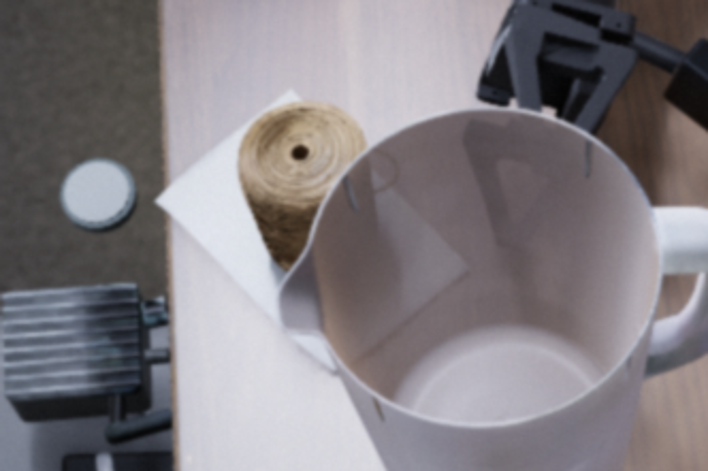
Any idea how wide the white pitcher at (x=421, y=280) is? About 0.19m, judging by the image.
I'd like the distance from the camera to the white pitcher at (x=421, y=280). The white pitcher at (x=421, y=280) sits about 1.41m away.
